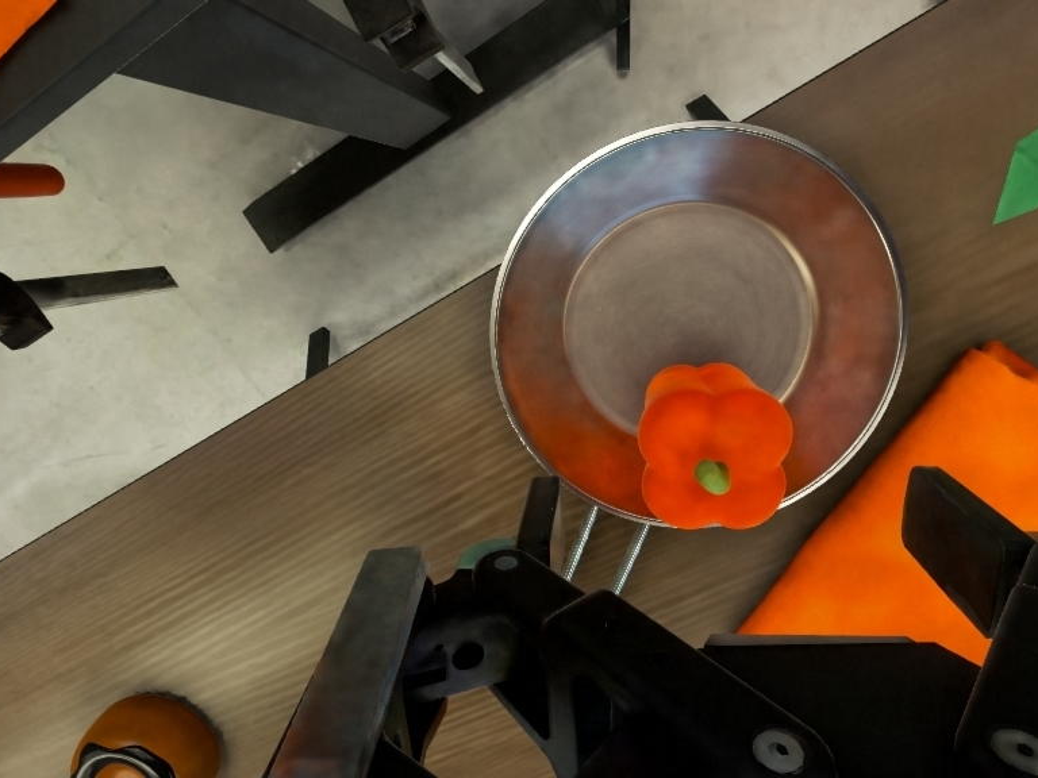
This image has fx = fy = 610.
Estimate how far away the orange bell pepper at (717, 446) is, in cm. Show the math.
Actual size: about 4.3 cm
Opposite edges: (639, 446), (790, 446)
Apparent size = 790 - 639 = 151 px
Distance = focal length * actual size / apparent size = 610 * 4.3 / 151 = 17.4 cm
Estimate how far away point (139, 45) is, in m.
0.21
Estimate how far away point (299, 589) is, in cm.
26.8
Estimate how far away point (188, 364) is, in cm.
100.2
